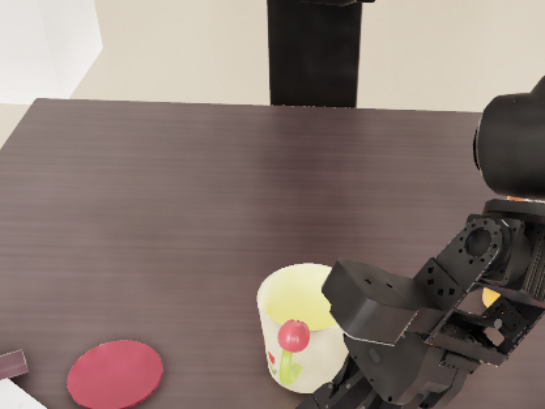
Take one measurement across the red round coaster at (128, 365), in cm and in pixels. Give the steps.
True size ≈ 9.0 cm
Edge pixels: (68, 376), (162, 376)
Size in the image = 162 − 68 = 94 px
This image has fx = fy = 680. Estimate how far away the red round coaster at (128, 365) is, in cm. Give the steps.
Depth = focal length × true size / size in the image = 680 × 9.0 / 94 = 65.1 cm
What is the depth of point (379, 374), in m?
0.486
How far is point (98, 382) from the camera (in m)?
0.662
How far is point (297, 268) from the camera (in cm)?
66.7
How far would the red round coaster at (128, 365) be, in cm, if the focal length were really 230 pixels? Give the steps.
Depth = focal length × true size / size in the image = 230 × 9.0 / 94 = 22.0 cm
